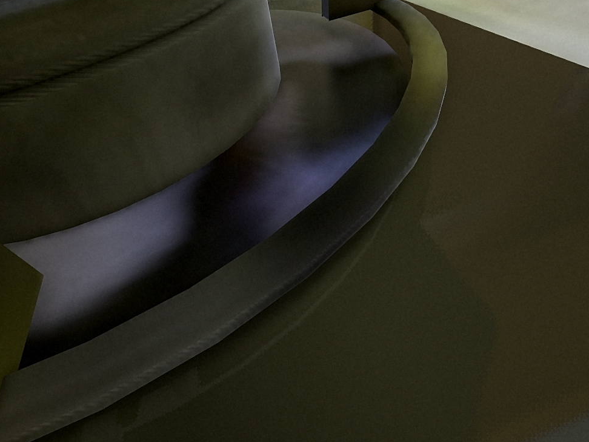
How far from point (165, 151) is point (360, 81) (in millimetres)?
63

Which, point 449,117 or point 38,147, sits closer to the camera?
point 38,147

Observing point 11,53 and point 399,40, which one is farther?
point 399,40

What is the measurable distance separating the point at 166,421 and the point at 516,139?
3.64 inches

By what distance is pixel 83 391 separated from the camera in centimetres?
3.9

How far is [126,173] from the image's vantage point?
7.4cm

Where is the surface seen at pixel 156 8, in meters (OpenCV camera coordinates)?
(-0.026, -0.040, 0.064)

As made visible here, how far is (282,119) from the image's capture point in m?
0.096

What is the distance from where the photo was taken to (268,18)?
100 millimetres

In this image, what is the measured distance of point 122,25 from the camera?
6.1 centimetres

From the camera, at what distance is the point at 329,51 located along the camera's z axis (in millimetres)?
125

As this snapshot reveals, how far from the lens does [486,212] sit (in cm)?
6.7

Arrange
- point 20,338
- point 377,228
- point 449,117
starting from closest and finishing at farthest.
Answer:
point 20,338, point 377,228, point 449,117

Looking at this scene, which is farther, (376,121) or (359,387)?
(376,121)

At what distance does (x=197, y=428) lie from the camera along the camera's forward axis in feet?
0.156

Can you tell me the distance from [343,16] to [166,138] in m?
0.088

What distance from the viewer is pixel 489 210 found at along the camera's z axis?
6.7 cm

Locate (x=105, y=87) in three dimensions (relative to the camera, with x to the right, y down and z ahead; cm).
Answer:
(-3.5, -2.5, 6.3)

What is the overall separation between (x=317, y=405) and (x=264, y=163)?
5.4 centimetres

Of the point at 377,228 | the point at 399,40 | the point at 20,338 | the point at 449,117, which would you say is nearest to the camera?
the point at 20,338

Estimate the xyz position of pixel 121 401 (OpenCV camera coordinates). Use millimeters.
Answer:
(-27, 28, 52)

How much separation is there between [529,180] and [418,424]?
0.182 ft

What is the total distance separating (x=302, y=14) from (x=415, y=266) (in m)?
0.149
